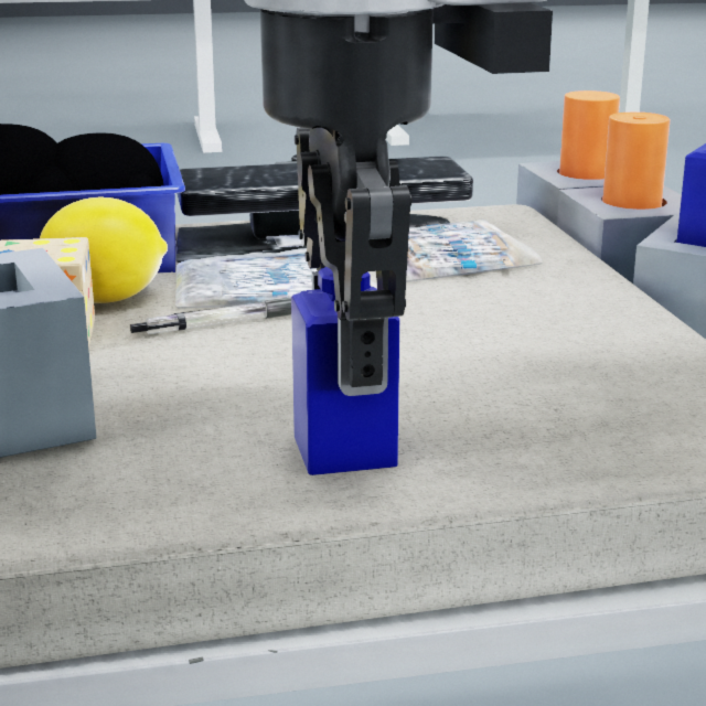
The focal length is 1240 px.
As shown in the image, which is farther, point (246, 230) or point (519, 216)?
point (519, 216)

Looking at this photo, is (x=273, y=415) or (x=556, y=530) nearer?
(x=556, y=530)

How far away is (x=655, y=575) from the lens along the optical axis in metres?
0.599

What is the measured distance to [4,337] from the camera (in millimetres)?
594

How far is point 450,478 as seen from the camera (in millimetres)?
594

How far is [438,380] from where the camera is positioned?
2.310 feet

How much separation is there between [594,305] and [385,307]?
32.5 cm

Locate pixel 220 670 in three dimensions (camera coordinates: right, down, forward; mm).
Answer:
(-59, 141, 552)

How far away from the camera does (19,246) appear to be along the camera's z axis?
2.479 ft

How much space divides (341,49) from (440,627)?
0.262 m

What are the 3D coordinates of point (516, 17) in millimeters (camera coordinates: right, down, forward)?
(67, -138, 511)

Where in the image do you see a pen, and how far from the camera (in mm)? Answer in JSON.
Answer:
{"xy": [253, 312], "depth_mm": 788}

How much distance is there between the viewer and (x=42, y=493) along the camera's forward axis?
58.0 centimetres

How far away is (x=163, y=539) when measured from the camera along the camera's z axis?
0.542 meters

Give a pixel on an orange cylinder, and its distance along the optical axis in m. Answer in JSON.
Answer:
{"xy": [643, 134], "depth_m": 0.923}

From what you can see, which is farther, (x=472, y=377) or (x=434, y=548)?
(x=472, y=377)

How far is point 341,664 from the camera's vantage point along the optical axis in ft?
1.849

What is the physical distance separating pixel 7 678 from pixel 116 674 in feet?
0.152
